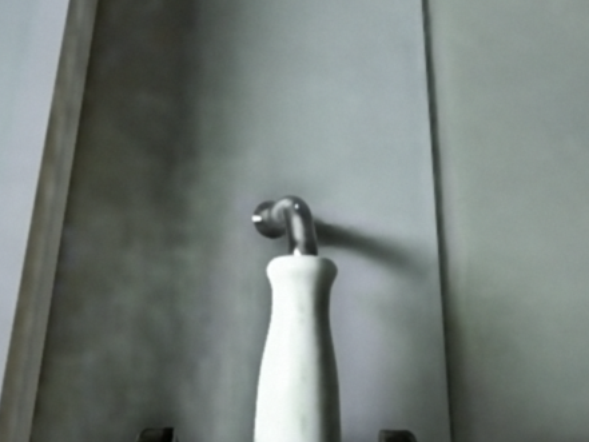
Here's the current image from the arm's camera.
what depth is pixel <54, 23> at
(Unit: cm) 10.1
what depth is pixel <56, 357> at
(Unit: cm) 10.3
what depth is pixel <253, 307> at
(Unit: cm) 12.5
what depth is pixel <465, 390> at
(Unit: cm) 15.1
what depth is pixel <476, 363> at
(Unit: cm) 15.6
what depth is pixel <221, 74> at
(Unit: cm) 13.9
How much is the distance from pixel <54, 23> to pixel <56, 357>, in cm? 8.2
